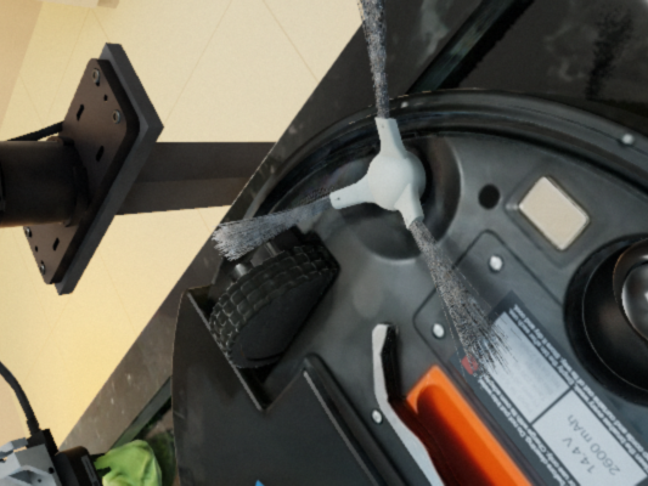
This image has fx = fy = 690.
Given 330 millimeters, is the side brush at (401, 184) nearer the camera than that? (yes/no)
yes
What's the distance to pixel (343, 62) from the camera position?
344 millimeters
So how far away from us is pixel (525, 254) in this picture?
226 millimeters
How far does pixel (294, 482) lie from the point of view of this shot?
316 millimeters
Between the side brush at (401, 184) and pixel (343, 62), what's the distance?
115 millimeters
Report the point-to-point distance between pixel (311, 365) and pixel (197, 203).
336 millimeters
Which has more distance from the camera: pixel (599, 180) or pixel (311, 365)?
pixel (311, 365)
